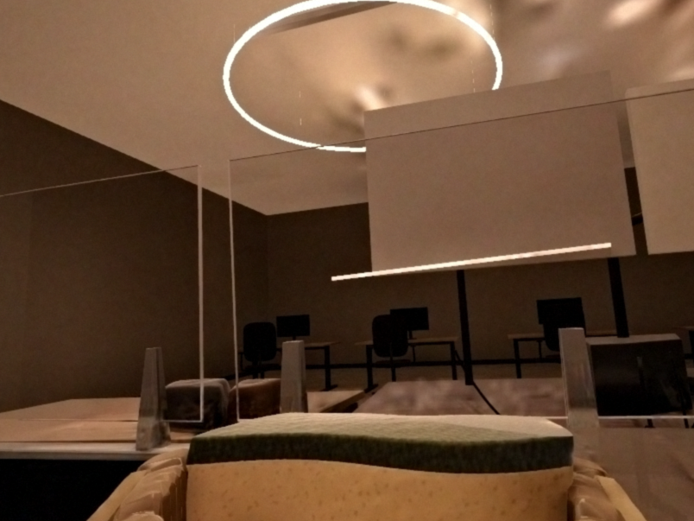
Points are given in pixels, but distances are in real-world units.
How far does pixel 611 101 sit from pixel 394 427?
39.17 inches

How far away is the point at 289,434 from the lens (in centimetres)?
11.8

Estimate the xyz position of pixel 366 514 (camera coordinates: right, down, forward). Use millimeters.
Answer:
(5, 62, 103)

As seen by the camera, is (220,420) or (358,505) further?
(220,420)

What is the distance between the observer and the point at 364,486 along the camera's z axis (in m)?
0.105

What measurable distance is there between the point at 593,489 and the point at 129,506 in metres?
0.101

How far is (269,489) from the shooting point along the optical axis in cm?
11.6

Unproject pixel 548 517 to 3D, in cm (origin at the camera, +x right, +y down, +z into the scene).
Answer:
(4.5, 5.8, 9.1)

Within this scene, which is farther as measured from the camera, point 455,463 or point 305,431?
point 305,431

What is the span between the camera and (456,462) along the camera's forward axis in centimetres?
9.5

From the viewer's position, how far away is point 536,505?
3.58 inches

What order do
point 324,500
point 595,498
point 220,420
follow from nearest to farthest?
point 595,498 → point 324,500 → point 220,420

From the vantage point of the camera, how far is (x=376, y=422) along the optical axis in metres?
0.129

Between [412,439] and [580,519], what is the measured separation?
0.038 metres

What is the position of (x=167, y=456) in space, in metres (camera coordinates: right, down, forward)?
(-0.050, 0.055, 0.122)

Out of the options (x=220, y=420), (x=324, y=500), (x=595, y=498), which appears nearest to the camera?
(x=595, y=498)

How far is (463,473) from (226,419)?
138.0cm

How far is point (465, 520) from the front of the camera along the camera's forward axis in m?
0.092

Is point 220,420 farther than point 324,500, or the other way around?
point 220,420

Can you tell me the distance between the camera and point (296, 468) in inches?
4.53

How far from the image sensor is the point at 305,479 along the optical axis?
11.3 cm
